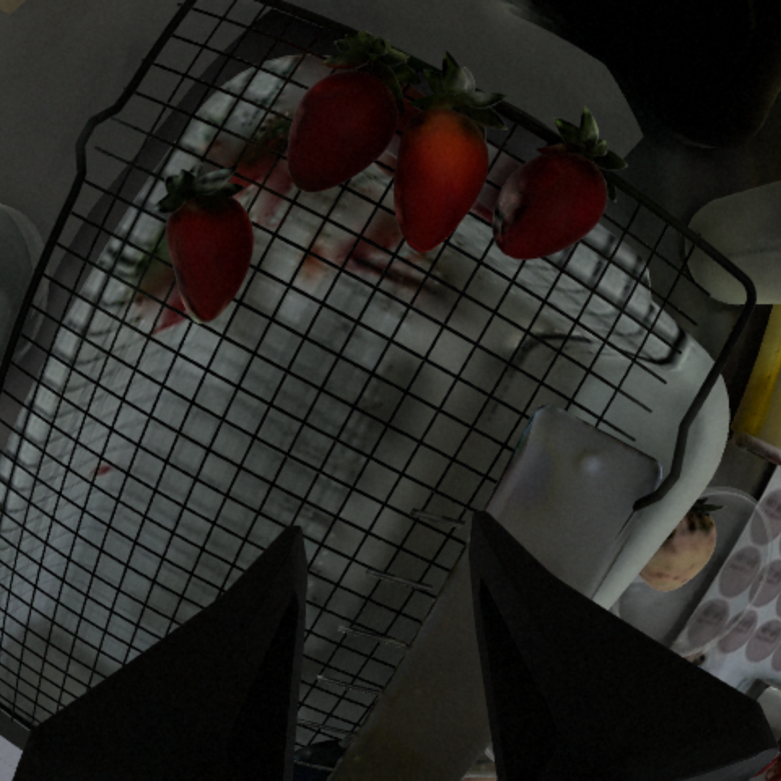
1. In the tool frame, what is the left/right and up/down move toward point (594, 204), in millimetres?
Move the gripper 68 millimetres right and 63 millimetres up.
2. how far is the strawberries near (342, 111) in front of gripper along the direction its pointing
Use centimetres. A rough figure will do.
8 centimetres ahead.
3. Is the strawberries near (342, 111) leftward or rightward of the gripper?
For the strawberries near (342, 111), it's left.
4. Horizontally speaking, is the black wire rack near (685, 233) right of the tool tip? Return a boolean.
True
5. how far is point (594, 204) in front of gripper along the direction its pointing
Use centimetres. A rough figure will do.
Point (594, 204) is 8 centimetres ahead.
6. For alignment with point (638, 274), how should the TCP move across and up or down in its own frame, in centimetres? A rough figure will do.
To line the gripper up with point (638, 274) in its own frame, it should move 10 centimetres right and 3 centimetres up.
